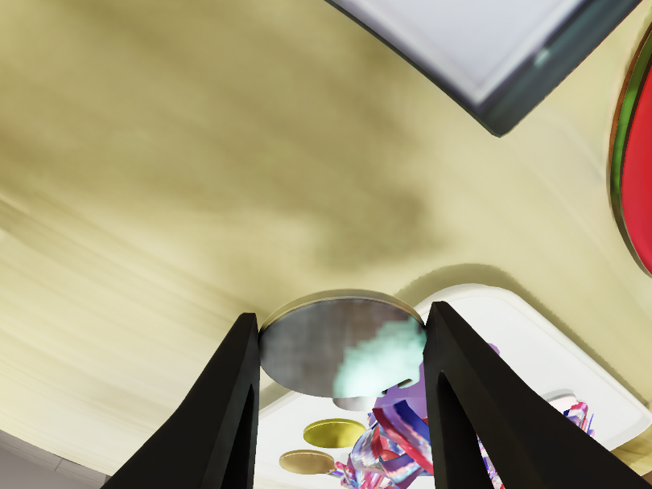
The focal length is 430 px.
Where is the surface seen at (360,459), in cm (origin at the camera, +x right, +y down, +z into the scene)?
(1.0, 6.2, 11.3)

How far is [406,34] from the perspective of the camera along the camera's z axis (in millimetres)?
76

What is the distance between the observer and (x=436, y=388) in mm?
85

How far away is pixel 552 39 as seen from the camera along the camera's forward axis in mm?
75

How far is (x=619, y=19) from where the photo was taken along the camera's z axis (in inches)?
2.77

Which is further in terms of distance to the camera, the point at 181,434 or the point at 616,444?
the point at 616,444

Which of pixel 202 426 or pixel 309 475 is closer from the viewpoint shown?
pixel 202 426

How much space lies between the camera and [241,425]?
82 millimetres

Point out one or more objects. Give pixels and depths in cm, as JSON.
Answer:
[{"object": "gold medal", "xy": [352, 431], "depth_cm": 24.7}, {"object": "bronze medal", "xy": [316, 458], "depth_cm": 27.3}]

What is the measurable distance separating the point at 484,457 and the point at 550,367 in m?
0.129

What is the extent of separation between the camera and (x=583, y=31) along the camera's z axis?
7.3 centimetres

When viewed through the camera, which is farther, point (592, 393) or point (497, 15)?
point (592, 393)

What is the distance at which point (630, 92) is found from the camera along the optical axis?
4.45 inches

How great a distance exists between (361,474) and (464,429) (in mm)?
215

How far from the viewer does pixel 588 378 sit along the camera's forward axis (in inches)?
9.10

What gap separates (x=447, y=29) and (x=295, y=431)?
0.792ft

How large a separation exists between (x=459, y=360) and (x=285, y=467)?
0.853ft

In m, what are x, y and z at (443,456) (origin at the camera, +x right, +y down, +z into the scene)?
(0.024, 0.043, 0.078)
